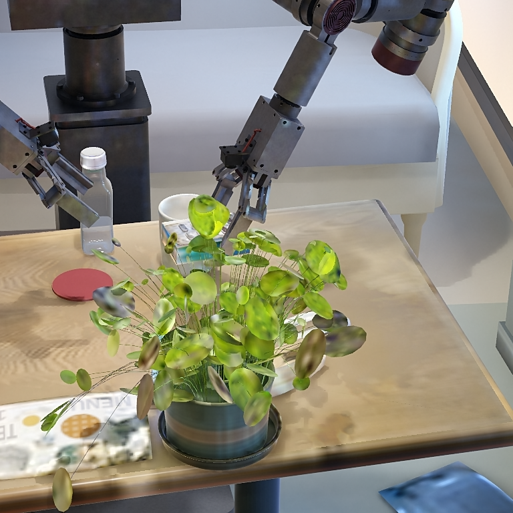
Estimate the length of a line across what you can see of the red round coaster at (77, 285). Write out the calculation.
Physical size ≈ 9.0 cm
Opposite edges: (52, 285), (112, 285)
Size in the image = 112 - 52 = 60 px
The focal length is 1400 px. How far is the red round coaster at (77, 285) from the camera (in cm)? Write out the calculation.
Distance = focal length × physical size / size in the image = 1400 × 9.0 / 60 = 210.0 cm
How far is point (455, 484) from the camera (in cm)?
275.2
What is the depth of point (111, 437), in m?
1.752
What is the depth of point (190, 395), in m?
1.649
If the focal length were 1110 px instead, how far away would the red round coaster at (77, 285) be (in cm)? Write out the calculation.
Distance = focal length × physical size / size in the image = 1110 × 9.0 / 60 = 166.5 cm
